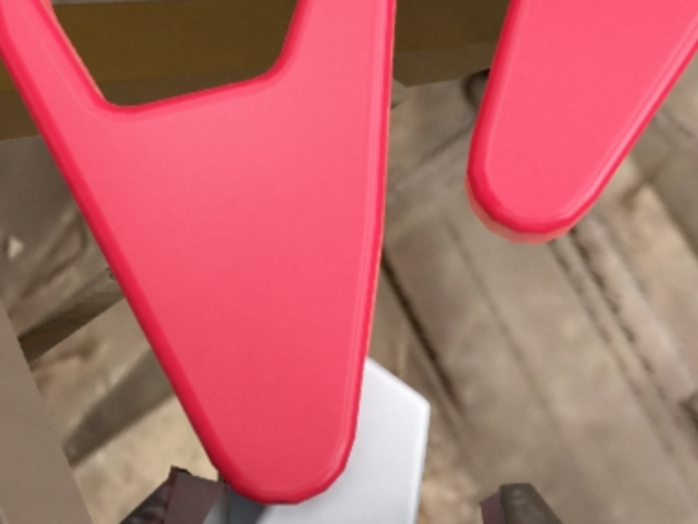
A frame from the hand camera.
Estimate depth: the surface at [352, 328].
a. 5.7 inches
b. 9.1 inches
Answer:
a. 5.7 inches
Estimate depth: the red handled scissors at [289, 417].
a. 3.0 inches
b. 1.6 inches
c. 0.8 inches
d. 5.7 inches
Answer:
d. 5.7 inches
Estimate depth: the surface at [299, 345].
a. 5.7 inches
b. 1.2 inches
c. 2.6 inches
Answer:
a. 5.7 inches
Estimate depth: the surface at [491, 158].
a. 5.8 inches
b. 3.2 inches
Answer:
a. 5.8 inches
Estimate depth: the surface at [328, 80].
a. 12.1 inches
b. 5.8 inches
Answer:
b. 5.8 inches
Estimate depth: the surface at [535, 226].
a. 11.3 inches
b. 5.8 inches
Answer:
b. 5.8 inches
